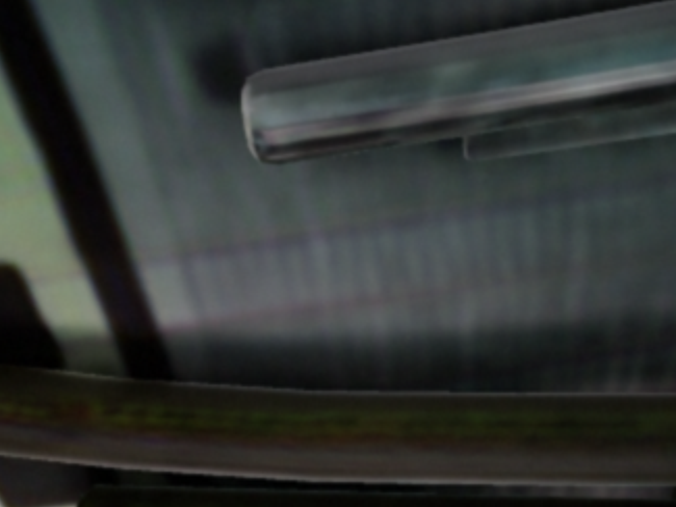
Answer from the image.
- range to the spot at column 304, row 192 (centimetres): 8
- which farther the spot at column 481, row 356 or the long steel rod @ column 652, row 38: spot at column 481, row 356
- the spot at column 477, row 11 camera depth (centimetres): 7
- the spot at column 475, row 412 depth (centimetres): 9
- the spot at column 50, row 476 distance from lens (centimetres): 11
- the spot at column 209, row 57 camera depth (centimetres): 8
